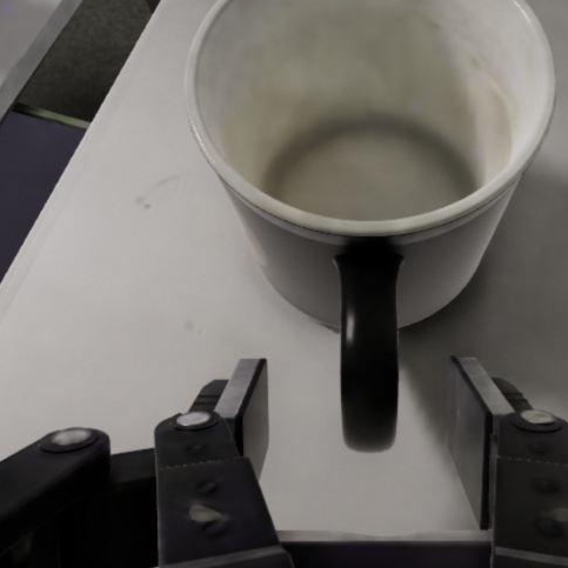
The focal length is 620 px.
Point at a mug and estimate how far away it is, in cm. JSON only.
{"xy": [392, 104], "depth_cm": 23.0}
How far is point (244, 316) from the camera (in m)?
0.217
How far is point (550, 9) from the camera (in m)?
0.273
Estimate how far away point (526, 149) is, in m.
0.138
